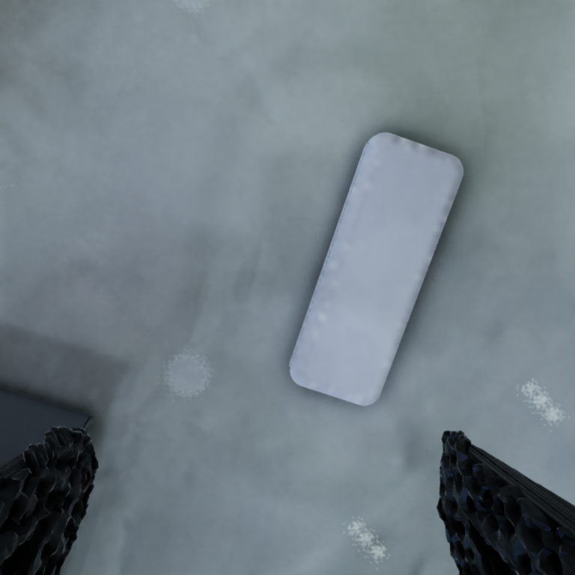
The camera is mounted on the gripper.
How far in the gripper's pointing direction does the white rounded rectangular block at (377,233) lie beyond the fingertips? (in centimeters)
11.7 centimeters

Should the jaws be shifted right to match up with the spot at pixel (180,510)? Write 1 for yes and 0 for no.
0

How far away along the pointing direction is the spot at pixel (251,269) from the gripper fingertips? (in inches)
5.2 inches

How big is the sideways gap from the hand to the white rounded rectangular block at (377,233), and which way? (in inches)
Right by 2.0 inches

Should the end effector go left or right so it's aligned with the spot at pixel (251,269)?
Left

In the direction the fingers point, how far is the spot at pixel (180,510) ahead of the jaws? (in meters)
0.096 meters

